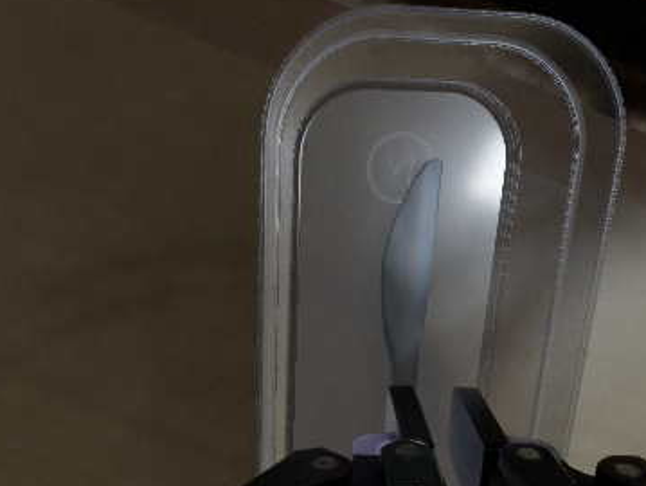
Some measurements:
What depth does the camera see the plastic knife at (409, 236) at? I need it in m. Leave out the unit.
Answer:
0.181
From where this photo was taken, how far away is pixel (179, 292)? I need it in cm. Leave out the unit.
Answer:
18.8
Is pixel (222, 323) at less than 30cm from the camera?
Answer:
Yes.
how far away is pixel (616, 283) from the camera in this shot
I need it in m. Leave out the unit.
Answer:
0.195
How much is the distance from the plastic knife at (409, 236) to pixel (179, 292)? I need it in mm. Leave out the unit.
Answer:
76
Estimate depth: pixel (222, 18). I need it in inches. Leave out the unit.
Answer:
7.1
